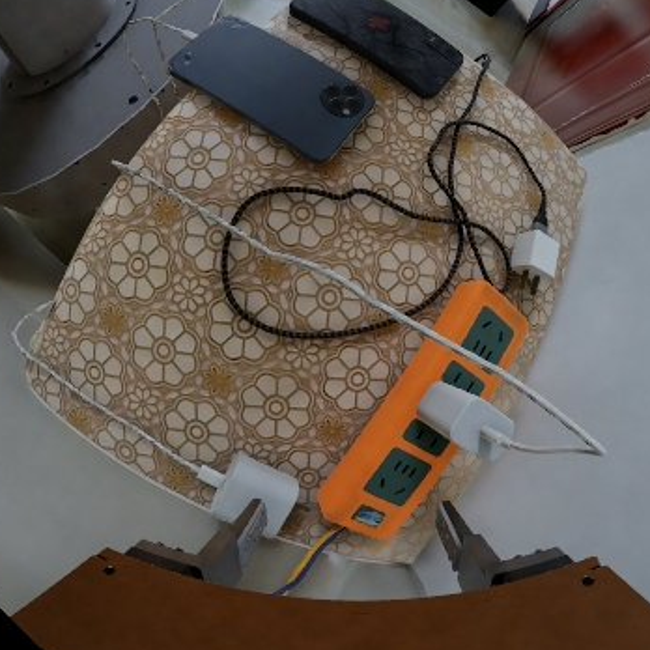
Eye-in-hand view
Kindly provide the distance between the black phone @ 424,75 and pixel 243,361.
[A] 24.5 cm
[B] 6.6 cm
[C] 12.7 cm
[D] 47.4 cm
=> A
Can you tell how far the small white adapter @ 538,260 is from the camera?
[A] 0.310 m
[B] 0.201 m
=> B
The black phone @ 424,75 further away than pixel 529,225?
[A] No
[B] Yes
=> A
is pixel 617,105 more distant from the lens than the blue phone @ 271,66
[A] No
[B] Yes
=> B
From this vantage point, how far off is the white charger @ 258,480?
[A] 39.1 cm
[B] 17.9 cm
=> B
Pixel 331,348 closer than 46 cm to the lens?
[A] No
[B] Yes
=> B
